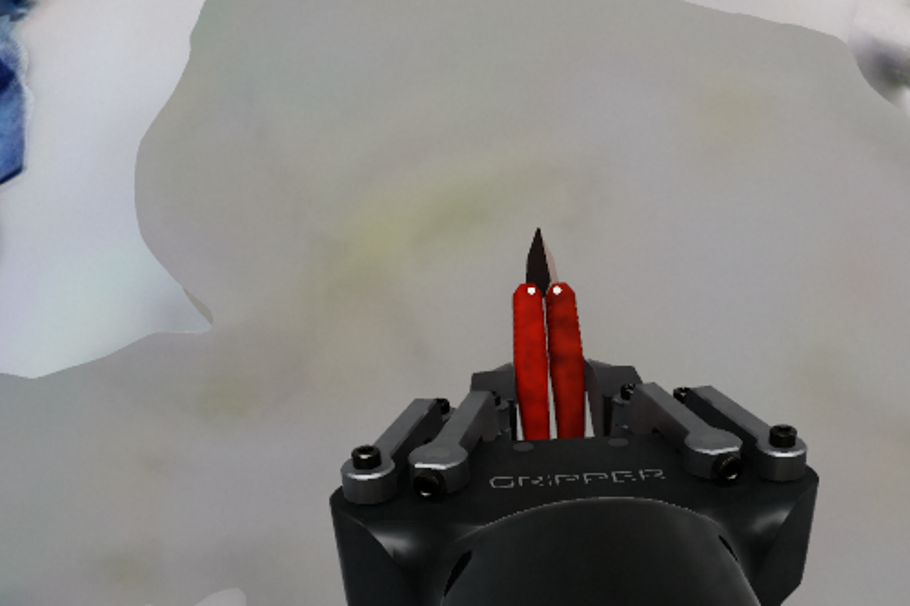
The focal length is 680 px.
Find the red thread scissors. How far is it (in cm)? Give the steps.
Position in the image: (535, 335)
Endpoints: (513, 335), (580, 331)
Apparent span = sqrt((580 - 513)**2 + (335 - 331)**2) = 67 px
Actual span ~ 2.3 cm
Distance = focal length * actual span / apparent span = 680 * 2.3 / 67 = 23.3 cm
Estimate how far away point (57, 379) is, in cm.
33.9
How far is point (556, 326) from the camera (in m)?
0.229
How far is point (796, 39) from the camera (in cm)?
45.1
